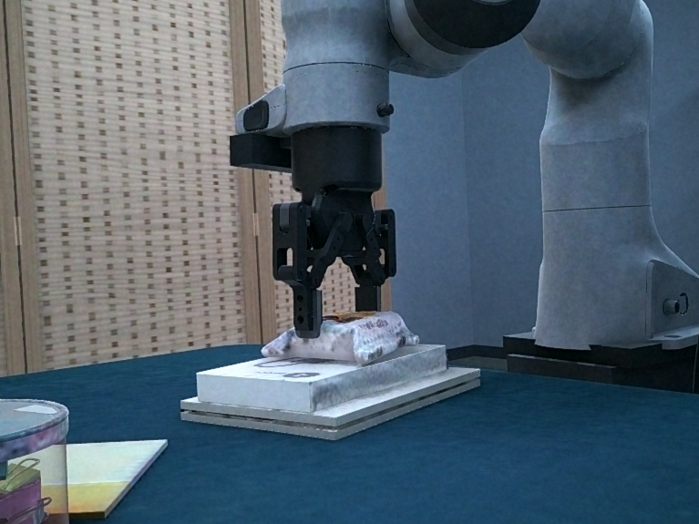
[INFO] depth at the white wrapped snack packet near (336,331): 64.1 cm
[INFO] the surface at (375,481) vs the surface at (414,18) farther: the surface at (414,18)
[INFO] the surface at (228,159) z distance from camera: 166.0 cm
